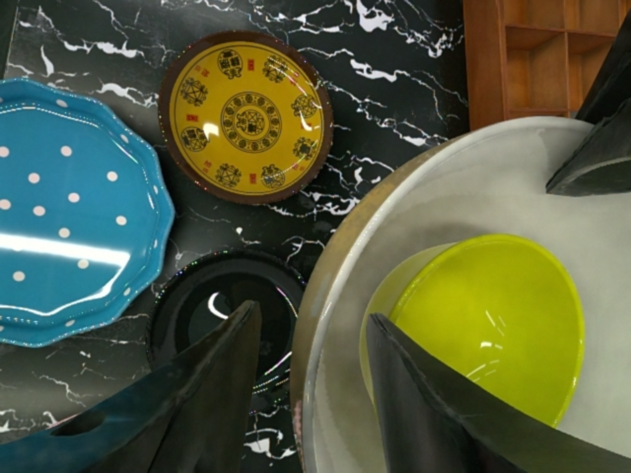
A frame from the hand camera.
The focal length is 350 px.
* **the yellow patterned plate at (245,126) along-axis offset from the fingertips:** 228 mm
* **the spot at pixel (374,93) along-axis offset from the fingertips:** 292 mm
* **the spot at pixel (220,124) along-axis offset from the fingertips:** 224 mm
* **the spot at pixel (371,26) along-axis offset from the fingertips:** 337 mm
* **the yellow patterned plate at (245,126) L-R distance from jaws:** 64 mm to the left
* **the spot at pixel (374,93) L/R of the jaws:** Right
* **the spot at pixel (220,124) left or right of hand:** Left
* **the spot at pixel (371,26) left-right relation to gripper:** Right
